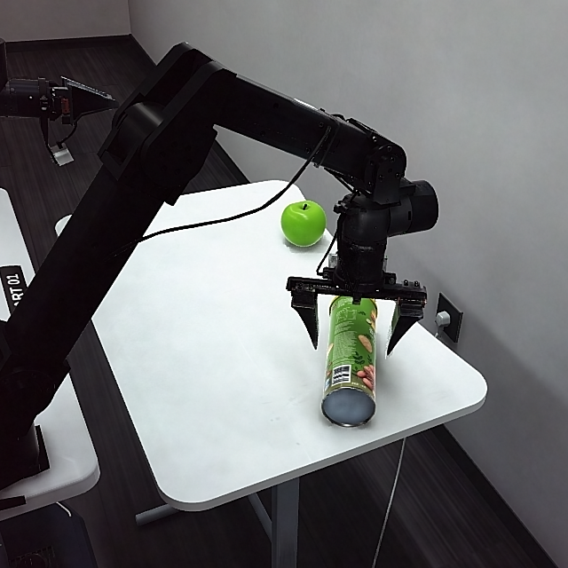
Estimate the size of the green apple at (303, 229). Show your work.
Physical size ≈ 8.1 cm
Edges: (303, 200), (303, 246)
Size in pixels = 246 - 200 = 46 px
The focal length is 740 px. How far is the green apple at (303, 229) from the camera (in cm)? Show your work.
Depth = focal length * physical size / size in pixels = 740 * 8.1 / 46 = 130.3 cm
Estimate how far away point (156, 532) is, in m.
1.565
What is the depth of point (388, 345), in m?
0.930
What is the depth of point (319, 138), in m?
0.742
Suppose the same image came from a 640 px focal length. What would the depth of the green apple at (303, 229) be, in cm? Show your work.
Depth = focal length * physical size / size in pixels = 640 * 8.1 / 46 = 112.7 cm
